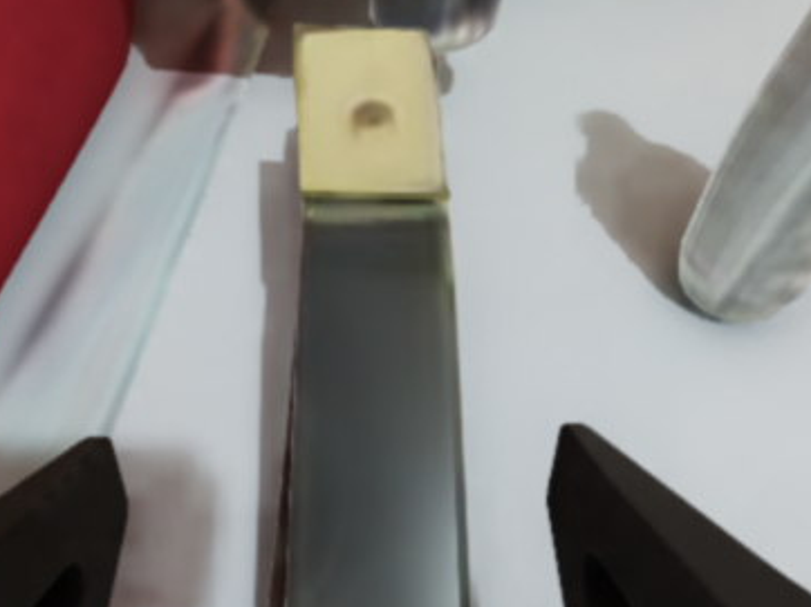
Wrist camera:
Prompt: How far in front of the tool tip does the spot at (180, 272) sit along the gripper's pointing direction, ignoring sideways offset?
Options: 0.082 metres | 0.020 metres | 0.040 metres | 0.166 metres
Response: 0.082 metres

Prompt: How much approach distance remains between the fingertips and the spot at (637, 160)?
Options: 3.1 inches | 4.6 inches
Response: 4.6 inches

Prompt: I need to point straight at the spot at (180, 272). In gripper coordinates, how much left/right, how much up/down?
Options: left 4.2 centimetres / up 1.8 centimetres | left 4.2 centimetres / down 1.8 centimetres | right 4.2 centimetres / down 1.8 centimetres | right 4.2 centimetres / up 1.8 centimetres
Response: left 4.2 centimetres / down 1.8 centimetres

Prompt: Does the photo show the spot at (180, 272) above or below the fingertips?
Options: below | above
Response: above

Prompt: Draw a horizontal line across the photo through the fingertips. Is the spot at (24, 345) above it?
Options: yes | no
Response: yes

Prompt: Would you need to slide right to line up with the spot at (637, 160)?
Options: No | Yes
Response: Yes

